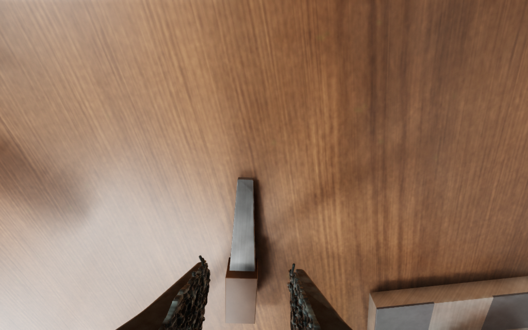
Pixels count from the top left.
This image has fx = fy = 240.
What planar move lines the claw up with point (336, 167), no forward motion? (in millimeters) right: 36; up: 37
In the image seen by the wrist camera, must the arm shift upward or downward to aim at point (477, 215)? up
Compute the x-y correction (end-effector frame, no approach) needed to point the gripper at point (497, 117). (in millimeters) right: 98; up: 59
Left or right: which way must the jaws travel to line up with point (477, 215)? right
How far ahead along the tool axis is point (477, 215) from the TCP? (in millimeters) Leave out the unit. 30
Along the gripper's pointing direction, how far is the fingertip plane from point (336, 167)? (in millimeters) Leave out the unit. 26
